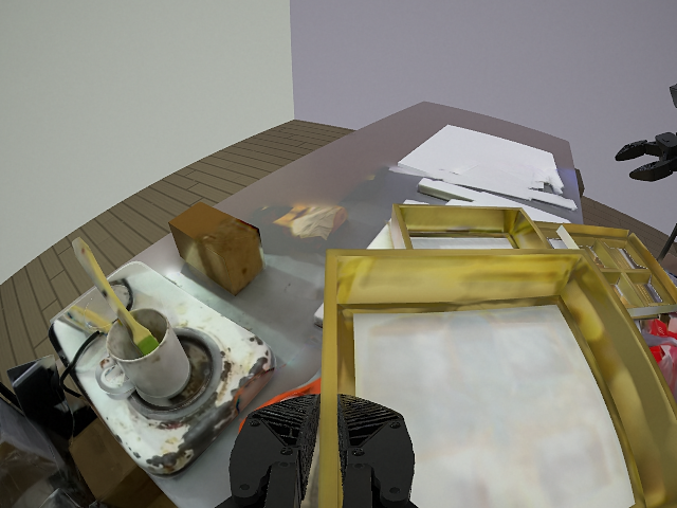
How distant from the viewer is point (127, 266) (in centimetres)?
49.6

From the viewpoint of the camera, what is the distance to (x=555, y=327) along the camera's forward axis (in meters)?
0.262

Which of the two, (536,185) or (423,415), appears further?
(536,185)

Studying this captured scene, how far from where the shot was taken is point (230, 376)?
1.147ft

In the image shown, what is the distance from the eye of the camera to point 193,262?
1.778 ft

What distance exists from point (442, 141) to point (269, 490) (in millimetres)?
1126

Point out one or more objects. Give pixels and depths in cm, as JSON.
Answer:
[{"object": "yellow brush", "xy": [147, 341], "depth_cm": 31.8}, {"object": "white mug", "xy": [166, 366], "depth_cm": 30.3}, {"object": "brown rectangular block", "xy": [217, 240], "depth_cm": 47.7}, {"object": "gold compartment tray", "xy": [614, 269], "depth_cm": 47.7}, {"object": "dark round ring", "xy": [203, 342], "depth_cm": 38.0}, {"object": "black cord", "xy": [79, 396], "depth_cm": 39.5}]

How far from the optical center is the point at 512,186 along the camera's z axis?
2.576 ft

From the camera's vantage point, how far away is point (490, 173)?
84.6 cm

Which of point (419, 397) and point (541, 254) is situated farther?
point (541, 254)

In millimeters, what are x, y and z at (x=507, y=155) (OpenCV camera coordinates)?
(576, -338, 972)

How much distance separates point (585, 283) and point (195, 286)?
0.549 m

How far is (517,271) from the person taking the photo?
27.0 cm

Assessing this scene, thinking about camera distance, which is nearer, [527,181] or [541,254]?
[541,254]

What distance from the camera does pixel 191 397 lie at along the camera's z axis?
32.0 cm

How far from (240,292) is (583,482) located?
501 mm

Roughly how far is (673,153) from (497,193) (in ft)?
1.518

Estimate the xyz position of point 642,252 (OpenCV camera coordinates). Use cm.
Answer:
(68.8, -0.4, 50.7)
